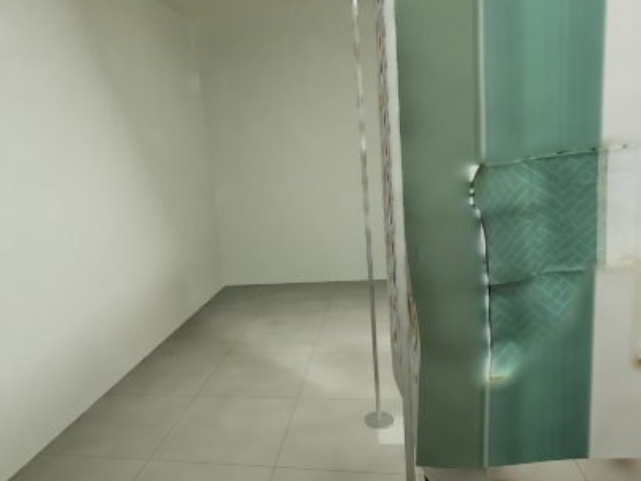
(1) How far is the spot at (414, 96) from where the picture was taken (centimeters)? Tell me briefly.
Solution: About 113.4 cm.
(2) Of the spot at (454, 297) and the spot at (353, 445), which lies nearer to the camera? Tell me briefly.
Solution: Closer: the spot at (454, 297)
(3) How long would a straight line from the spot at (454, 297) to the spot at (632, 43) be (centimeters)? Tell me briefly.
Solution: It comes to 66.2 cm.
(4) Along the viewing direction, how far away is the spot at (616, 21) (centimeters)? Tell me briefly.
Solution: 113.7 cm or so.
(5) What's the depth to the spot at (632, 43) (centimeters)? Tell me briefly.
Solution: Roughly 114.6 cm.
